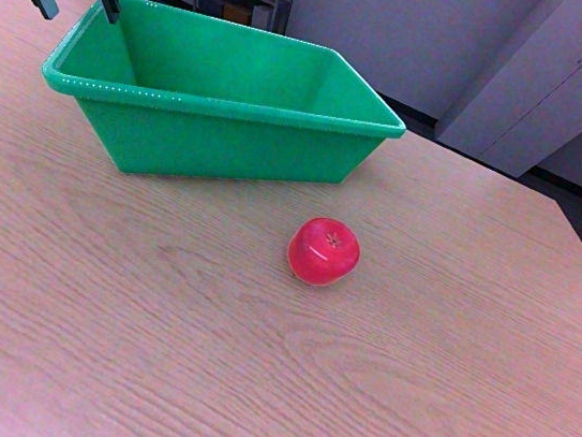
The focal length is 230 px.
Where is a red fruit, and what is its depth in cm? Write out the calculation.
Location: (340, 251)
Endpoints: (298, 276), (347, 227)
Size in the image = √((347 − 298)² + (276 − 227)²) = 69 px
Real size ≈ 7.5 cm
Distance = focal length × real size ÷ size in the image = 230 × 7.5 ÷ 69 = 25.0 cm
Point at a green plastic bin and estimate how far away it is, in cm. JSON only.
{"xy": [202, 74], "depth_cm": 45.1}
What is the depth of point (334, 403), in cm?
21.2
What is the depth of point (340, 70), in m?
0.449
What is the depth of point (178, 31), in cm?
39.9
